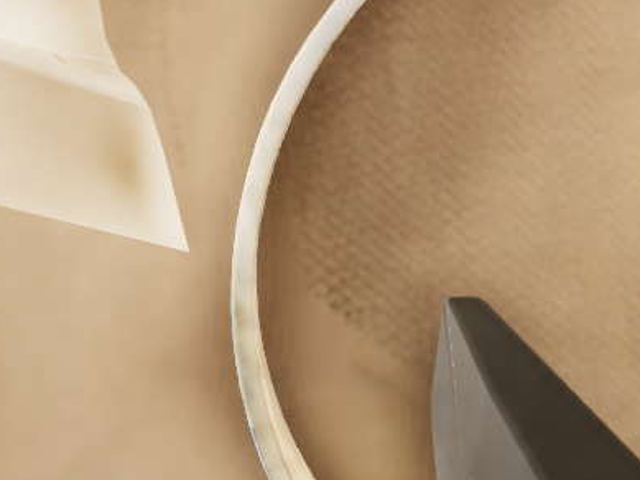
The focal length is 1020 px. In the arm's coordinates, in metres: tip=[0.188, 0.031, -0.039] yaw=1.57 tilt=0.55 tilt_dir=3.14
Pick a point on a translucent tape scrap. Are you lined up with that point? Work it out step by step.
Translucent tape scrap: pixel (13, 102)
Going straight down, the gripper lands at: (199, 323)
Error right in the picture ~ -0.018 m
Error up in the picture ~ 0.022 m
Picture right, in the arm's axes = (cos(yaw), sin(yaw)) = (cos(1.57), sin(1.57)) = (0.001, 1.000)
Picture up, in the arm's axes = (-sin(yaw), cos(yaw)) = (-1.000, 0.001)
Move = error right * picture right + error up * picture up = -0.018 * (0.001, 1.000) + 0.022 * (-1.000, 0.001) = (-0.022, -0.018) m
Target = tip + move = (0.188, 0.031) + (-0.022, -0.018) = (0.166, 0.013) m
Length of the move = sqrt((-0.022)**2 + (-0.018)**2) = 0.028 m
Lined up (within 0.02 m)? 0.028 >= 0.02, so no
